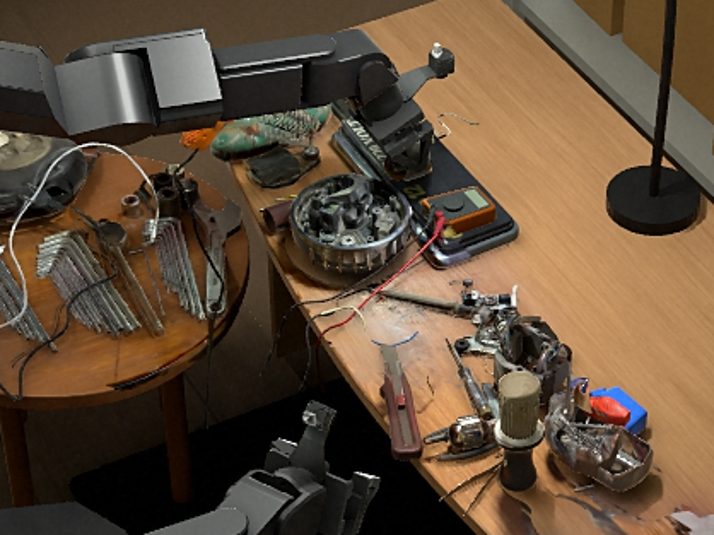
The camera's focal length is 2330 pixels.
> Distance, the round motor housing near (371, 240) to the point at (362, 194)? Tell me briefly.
Approximately 0.07 metres.
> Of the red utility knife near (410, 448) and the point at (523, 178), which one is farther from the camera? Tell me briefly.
My answer is the point at (523, 178).
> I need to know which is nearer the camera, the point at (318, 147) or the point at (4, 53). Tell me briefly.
The point at (4, 53) is nearer.
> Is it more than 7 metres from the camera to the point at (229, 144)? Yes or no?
no
